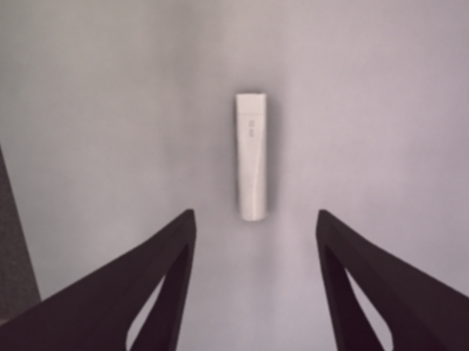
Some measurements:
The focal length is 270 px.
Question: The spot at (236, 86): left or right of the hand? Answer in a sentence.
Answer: The side of the gripper that the spot at (236, 86) is on is the left.

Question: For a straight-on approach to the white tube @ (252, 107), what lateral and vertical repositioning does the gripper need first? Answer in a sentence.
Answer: Before approaching the white tube @ (252, 107), the arm must first move 0.2 cm left and 2.7 cm up.

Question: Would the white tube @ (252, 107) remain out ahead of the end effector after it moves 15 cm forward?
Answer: no

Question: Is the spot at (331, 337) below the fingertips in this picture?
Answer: Yes.

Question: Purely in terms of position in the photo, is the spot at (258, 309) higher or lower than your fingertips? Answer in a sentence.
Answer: In the photo, the spot at (258, 309) appears lower than the fingertips.

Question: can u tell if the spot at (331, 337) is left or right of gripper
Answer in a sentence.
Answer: For alignment with the spot at (331, 337), the direction of travel is right.

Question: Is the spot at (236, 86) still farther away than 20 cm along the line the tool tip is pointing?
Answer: no

